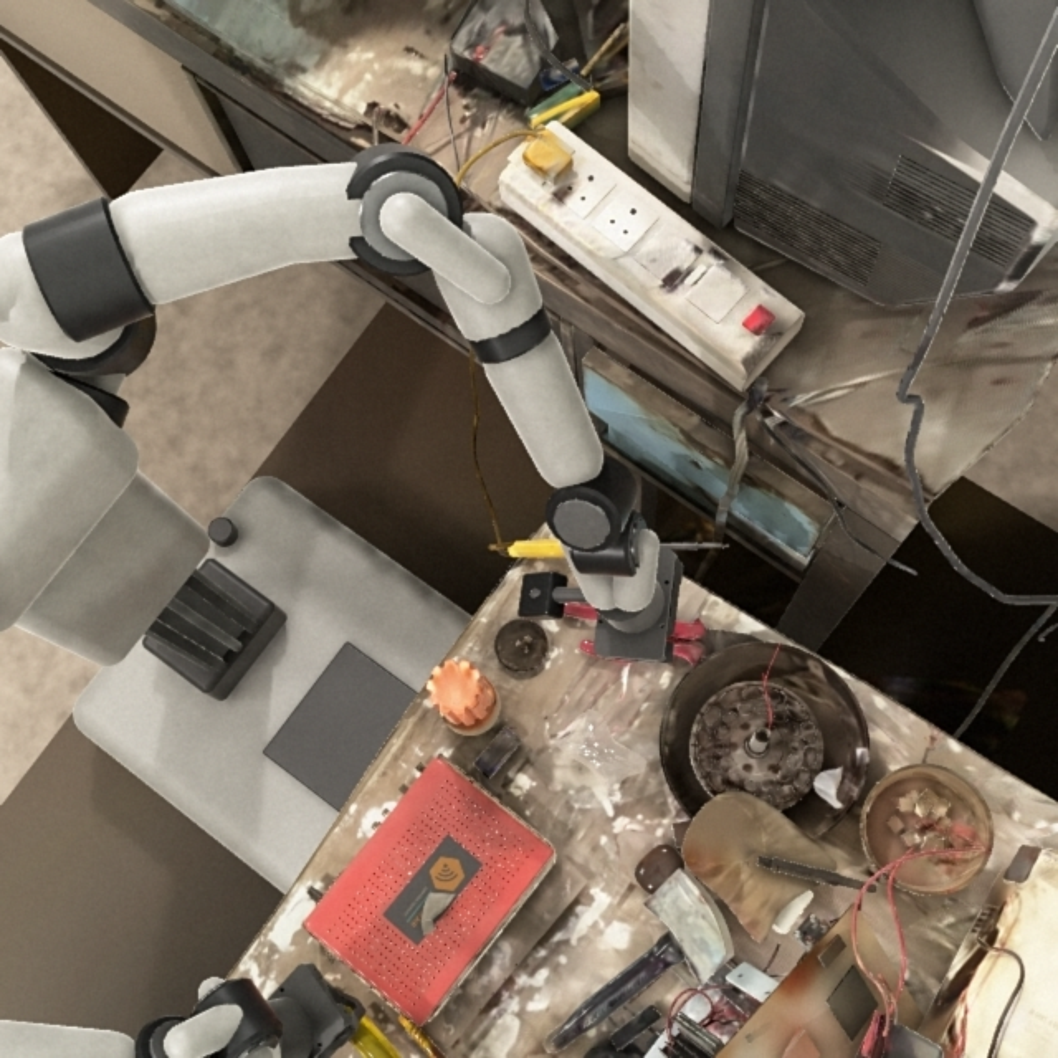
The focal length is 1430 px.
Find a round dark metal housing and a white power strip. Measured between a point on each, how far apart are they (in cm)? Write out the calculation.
Round dark metal housing: pixel (759, 754), depth: about 133.3 cm
White power strip: pixel (546, 187), depth: about 132.5 cm
Offset across the image: about 56.4 cm
Depth offset = 133.3 - 132.5 = 0.8 cm
Straight-line distance = sqrt(offset across the image^2 + depth offset^2) = sqrt(56.4^2 + 0.8^2) = 56.4 cm
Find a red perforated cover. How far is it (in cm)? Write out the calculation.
Pixel: (462, 863)
Opposite edges: (360, 976), (497, 804)
Size in pixels = sqrt((497 - 360)^2 + (976 - 804)^2) = 220 px
Actual size: about 20.1 cm
Distance from the camera = focal length * actual size / size in pixels = 1430 * 20.1 / 220 = 130.7 cm
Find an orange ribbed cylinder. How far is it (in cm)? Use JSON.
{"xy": [465, 703], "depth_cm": 130.5}
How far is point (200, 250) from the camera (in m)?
0.984
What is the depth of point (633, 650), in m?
1.277
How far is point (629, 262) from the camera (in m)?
1.301
